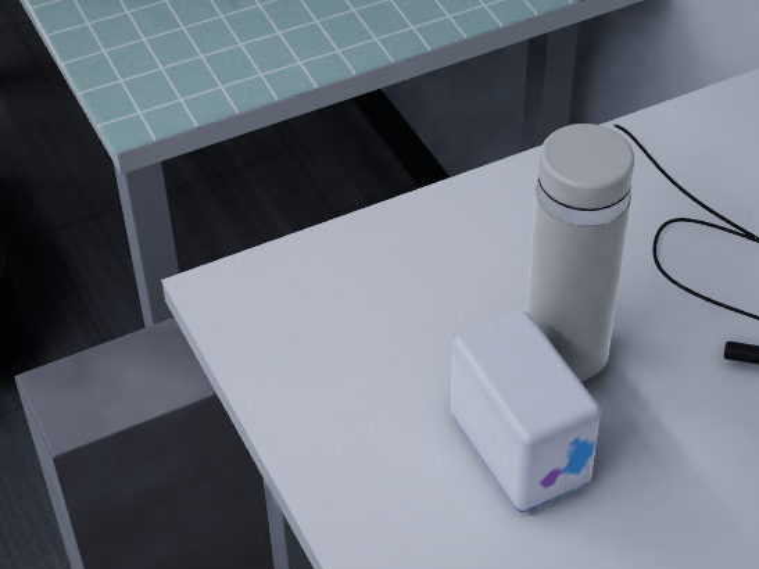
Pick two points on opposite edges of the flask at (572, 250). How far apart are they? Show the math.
True span ≈ 6.7 cm
Opposite edges: (531, 246), (622, 256)
Apparent span = sqrt((622 - 531)^2 + (256 - 246)^2) = 92 px
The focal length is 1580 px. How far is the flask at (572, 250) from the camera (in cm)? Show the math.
Distance from the camera = focal length * true span / apparent span = 1580 * 6.7 / 92 = 115.1 cm
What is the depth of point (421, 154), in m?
2.404
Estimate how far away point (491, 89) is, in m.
2.114
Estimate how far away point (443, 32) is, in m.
1.522
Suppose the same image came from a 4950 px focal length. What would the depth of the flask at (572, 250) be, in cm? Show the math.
Distance from the camera = focal length * true span / apparent span = 4950 * 6.7 / 92 = 360.5 cm
